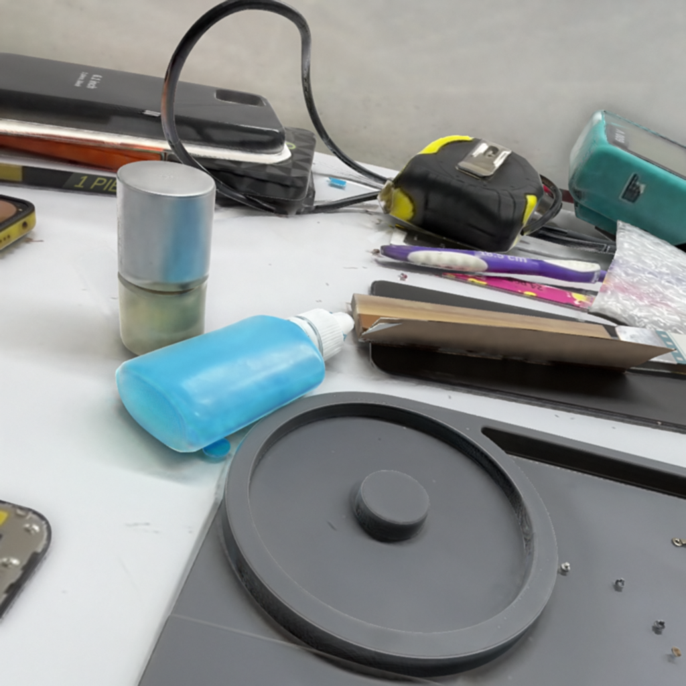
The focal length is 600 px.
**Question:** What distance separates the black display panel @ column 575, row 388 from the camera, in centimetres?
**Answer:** 22 centimeters

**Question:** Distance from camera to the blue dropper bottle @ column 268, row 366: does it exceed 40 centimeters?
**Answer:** No

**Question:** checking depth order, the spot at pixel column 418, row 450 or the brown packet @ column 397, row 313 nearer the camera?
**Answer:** The spot at pixel column 418, row 450

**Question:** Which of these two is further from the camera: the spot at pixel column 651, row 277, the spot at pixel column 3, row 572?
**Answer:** The spot at pixel column 651, row 277

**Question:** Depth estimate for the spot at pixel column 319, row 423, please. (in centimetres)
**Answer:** 18 centimeters

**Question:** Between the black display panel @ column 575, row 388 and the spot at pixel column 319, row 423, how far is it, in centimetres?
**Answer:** 10 centimeters

